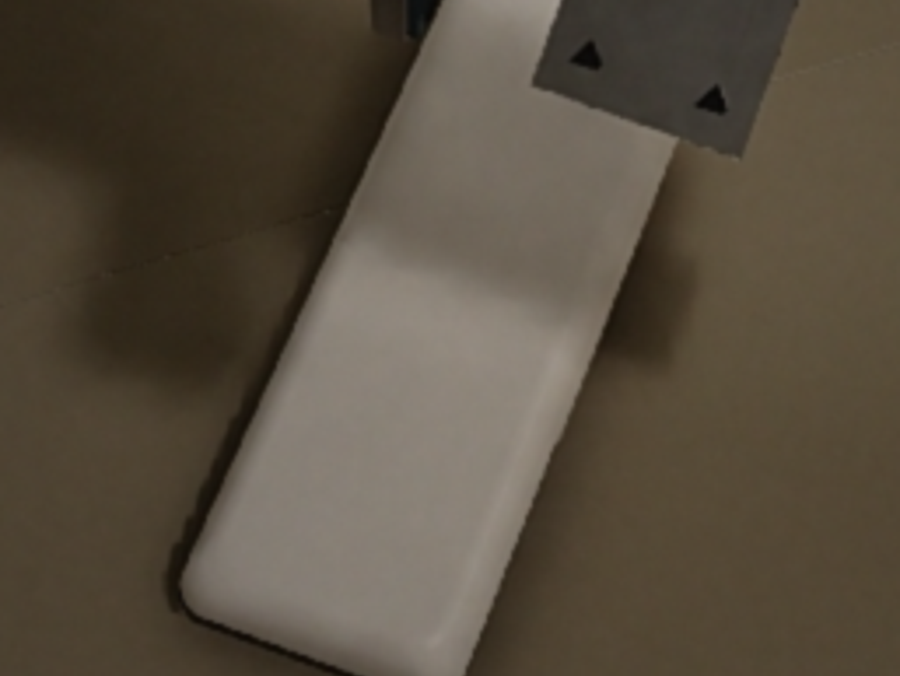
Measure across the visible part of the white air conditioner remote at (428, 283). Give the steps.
Actual size ≈ 5.5 cm
Edges: (332, 245), (595, 350)
Size in pixels = √((595 − 332)² + (350 − 245)²) = 283 px
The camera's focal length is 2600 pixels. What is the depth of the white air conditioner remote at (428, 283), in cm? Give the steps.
Depth = focal length × actual size / size in pixels = 2600 × 5.5 / 283 = 50.5 cm
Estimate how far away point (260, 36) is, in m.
0.55
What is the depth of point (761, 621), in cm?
49.5
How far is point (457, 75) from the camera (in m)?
0.52
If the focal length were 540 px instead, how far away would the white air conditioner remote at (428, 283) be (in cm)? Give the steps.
Depth = focal length × actual size / size in pixels = 540 × 5.5 / 283 = 10.5 cm
